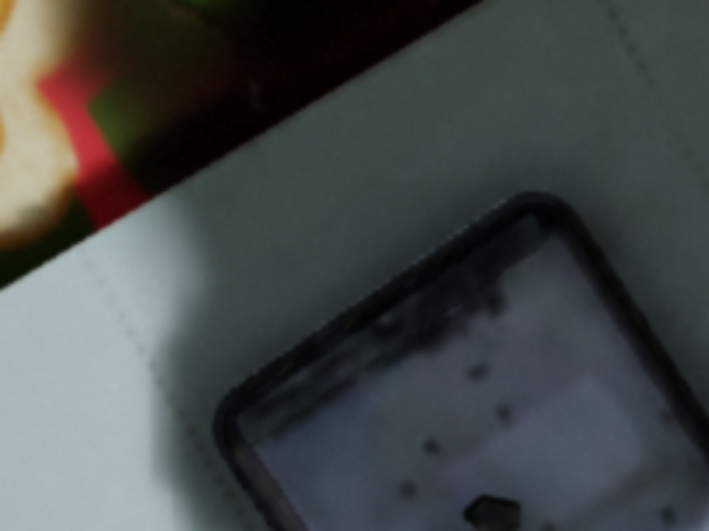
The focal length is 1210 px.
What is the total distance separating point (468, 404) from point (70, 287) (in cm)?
7.1

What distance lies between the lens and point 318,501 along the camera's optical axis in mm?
207

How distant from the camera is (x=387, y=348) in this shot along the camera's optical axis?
0.666 feet

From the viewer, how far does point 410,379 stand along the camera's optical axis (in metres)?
0.20

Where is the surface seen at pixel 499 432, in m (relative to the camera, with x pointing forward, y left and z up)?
(0.205, -0.025, -0.029)

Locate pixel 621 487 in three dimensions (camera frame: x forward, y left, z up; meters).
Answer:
(0.204, -0.046, -0.038)

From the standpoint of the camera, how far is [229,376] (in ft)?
0.69

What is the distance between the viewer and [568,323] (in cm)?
20.4

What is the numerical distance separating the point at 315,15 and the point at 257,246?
7.38 inches

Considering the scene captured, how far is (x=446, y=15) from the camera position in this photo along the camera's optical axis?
0.38 meters

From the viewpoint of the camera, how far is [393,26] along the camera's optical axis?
38.1cm

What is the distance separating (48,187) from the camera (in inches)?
15.20

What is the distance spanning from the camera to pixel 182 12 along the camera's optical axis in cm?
38.0

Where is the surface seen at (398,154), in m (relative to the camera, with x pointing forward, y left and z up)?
(0.207, -0.008, 0.019)
